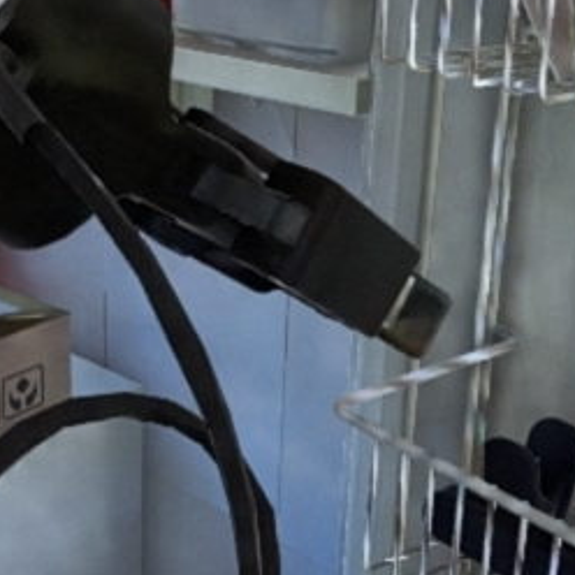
Range to the point at 337,485, in millimeters?

1163 millimetres

Checking: how far is the white tray at 272,8 from my camera right now, in millimeters?

714 millimetres

Distance from camera: which is greater, the point at 260,26 or the point at 140,316?

The point at 140,316

